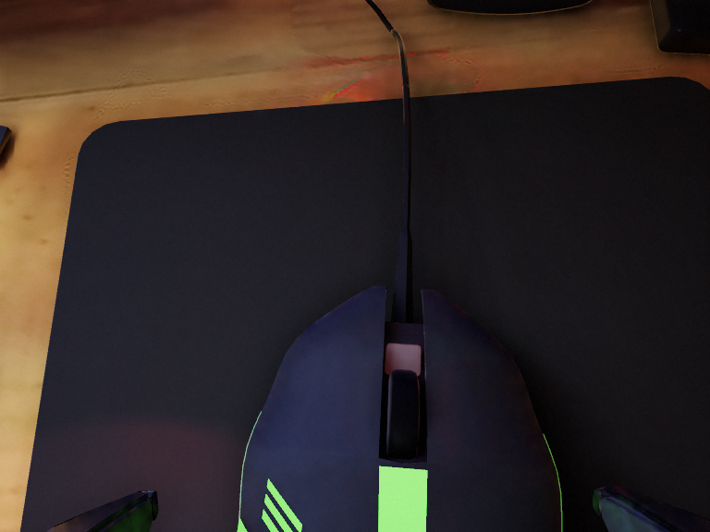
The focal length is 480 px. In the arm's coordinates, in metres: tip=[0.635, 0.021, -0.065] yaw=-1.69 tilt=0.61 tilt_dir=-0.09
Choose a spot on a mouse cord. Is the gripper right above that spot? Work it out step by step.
Mouse cord: at (405, 271)
Where the gripper would land: (373, 488)
Error right in the picture ≈ 0.009 m
Error up in the picture ≈ 0.052 m
Picture right, in the arm's axes = (cos(yaw), sin(yaw)) = (cos(-1.69), sin(-1.69)) = (-0.119, -0.993)
Picture up, in the arm's axes = (-sin(yaw), cos(yaw)) = (0.993, -0.119)
Move = error right · picture right + error up · picture up = 0.009 · (-0.119, -0.993) + 0.052 · (0.993, -0.119) = (0.051, -0.015) m
Target = tip + move = (0.635, 0.021) + (0.051, -0.015) = (0.686, 0.006) m
Distance to move = √(0.051² + (-0.015)²) = 0.053 m
Lined up (within 0.02 m)? 0.053 ≥ 0.02, so no
